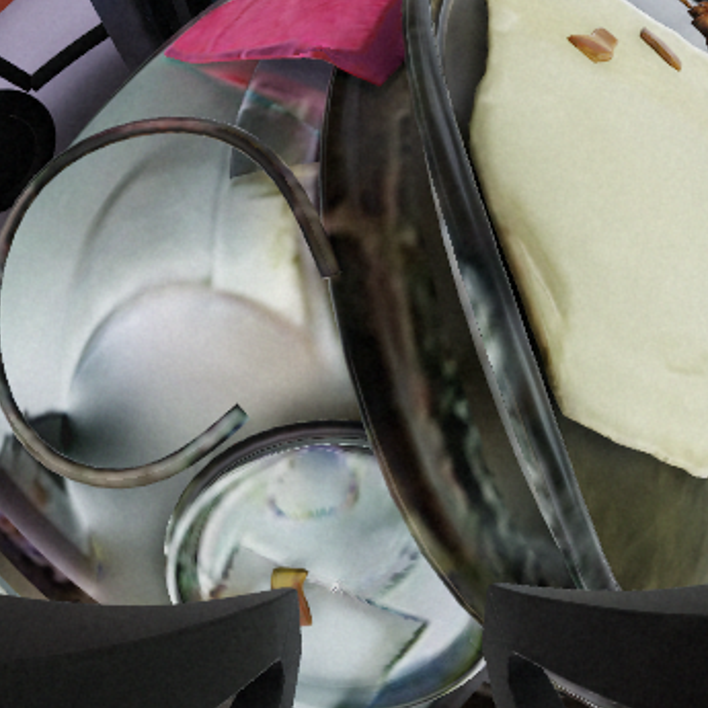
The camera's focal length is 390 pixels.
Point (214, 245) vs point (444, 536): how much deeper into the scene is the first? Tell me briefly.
6.2 cm.

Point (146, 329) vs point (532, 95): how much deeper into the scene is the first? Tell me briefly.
5.7 cm.

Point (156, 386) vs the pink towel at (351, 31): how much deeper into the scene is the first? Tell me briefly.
3.8 cm.

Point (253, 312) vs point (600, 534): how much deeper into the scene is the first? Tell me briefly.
6.8 cm.

